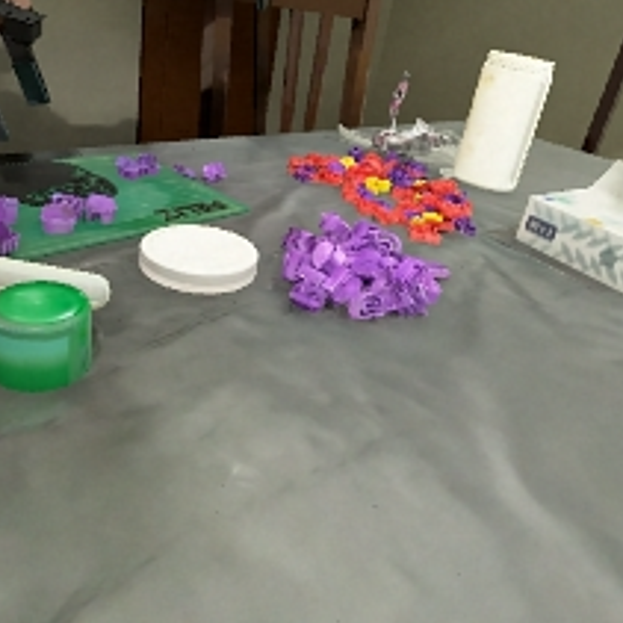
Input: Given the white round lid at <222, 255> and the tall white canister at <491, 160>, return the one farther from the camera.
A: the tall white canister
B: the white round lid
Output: A
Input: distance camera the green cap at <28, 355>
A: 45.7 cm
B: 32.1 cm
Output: B
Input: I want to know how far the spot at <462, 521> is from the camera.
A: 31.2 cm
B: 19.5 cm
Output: A
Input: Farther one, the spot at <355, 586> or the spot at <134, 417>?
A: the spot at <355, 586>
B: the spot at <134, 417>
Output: B
